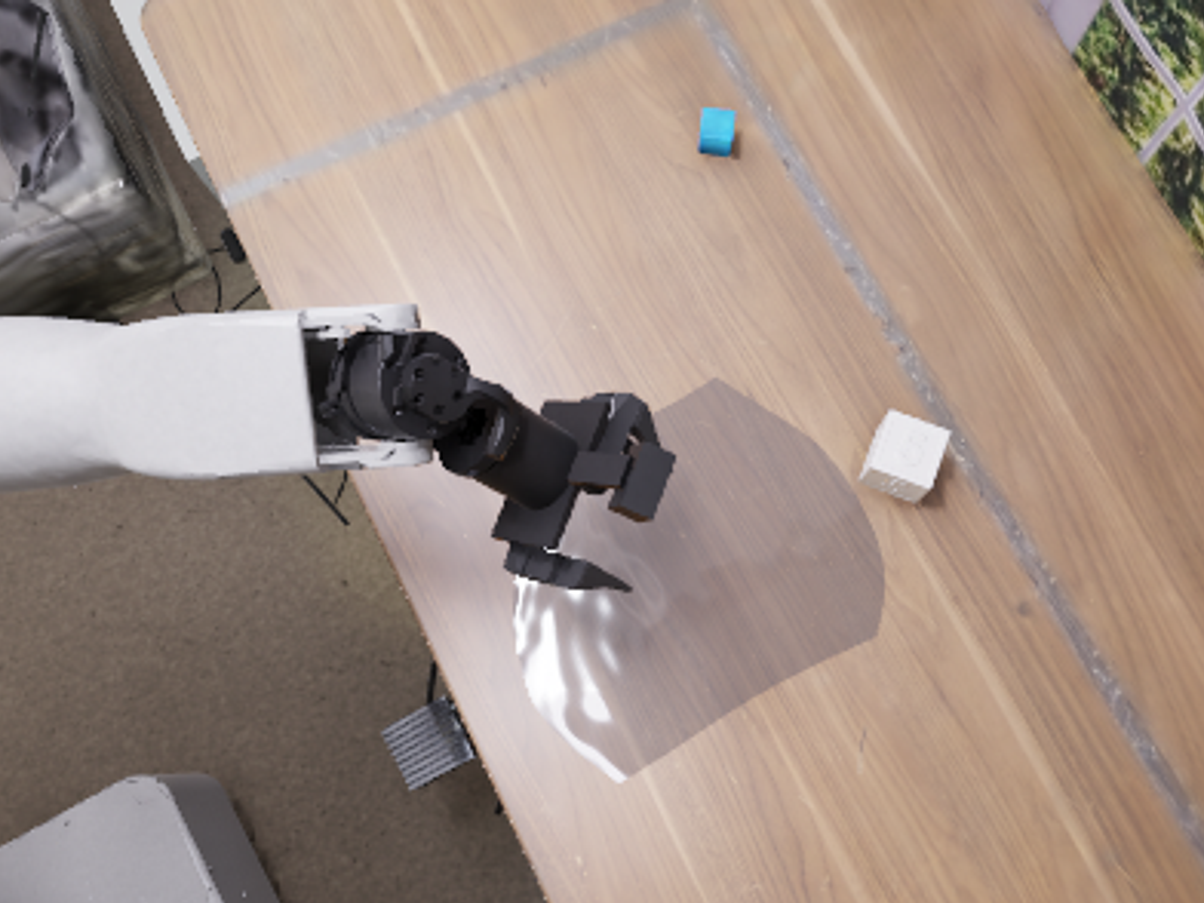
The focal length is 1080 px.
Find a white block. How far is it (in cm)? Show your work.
Pixel: (907, 453)
Edge pixels: (890, 494), (918, 419)
Size in the image = √((918 - 890)² + (494 - 419)²) = 80 px
Actual size ≈ 6.6 cm
Depth = focal length × actual size / size in the image = 1080 × 6.6 / 80 = 89.1 cm
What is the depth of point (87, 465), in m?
0.623
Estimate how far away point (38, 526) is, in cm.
177.2
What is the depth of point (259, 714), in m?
1.718
